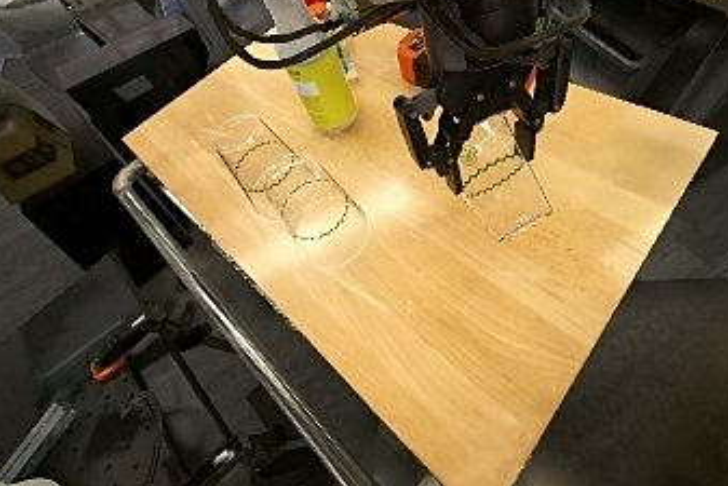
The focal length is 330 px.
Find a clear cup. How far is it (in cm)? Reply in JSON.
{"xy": [297, 180], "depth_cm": 30.1}
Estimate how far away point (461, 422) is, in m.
0.28
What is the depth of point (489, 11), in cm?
18.9
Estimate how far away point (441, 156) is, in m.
0.28
